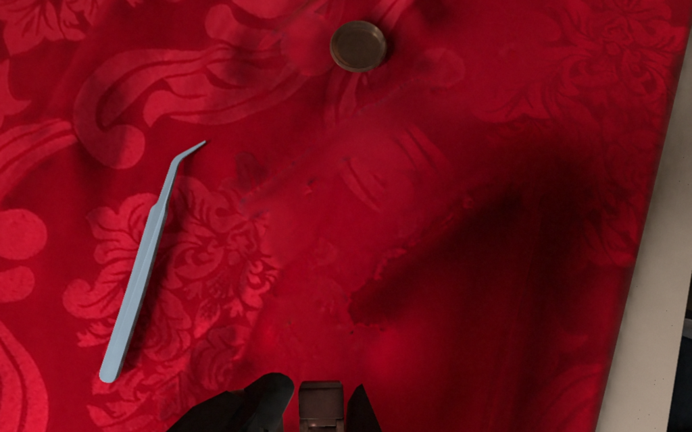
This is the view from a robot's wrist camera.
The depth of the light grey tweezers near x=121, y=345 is 0.13 metres.
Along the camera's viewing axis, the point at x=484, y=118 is 0.15 metres out.
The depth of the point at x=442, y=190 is 0.14 metres.
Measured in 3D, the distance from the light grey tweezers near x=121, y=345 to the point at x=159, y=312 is 0.02 metres.
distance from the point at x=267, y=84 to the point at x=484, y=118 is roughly 0.13 metres
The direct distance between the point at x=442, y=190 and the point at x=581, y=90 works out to 0.11 metres.
